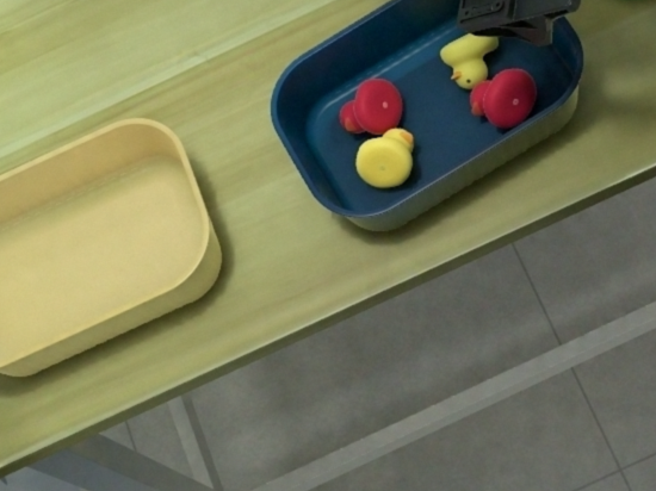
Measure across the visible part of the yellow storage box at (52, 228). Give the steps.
Physical size ≈ 16.3 cm
Endpoints: (23, 164), (104, 341)
Size in the image = √((104 − 23)² + (341 − 164)²) = 195 px
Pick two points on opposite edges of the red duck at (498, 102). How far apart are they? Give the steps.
Physical size ≈ 5.5 cm
Endpoints: (474, 115), (535, 85)
Size in the image = √((535 − 474)² + (115 − 85)²) = 68 px
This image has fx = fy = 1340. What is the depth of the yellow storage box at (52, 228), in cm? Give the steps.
Distance = focal length × physical size ÷ size in the image = 1340 × 16.3 ÷ 195 = 112.0 cm
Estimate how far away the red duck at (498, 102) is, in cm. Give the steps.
Distance = focal length × physical size ÷ size in the image = 1340 × 5.5 ÷ 68 = 108.4 cm
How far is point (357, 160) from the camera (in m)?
1.084
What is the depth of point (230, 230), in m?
1.123
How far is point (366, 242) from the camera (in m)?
1.095
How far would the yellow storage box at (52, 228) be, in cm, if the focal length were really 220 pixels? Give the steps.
Distance = focal length × physical size ÷ size in the image = 220 × 16.3 ÷ 195 = 18.4 cm
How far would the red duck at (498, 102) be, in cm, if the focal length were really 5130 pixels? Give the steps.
Distance = focal length × physical size ÷ size in the image = 5130 × 5.5 ÷ 68 = 414.9 cm
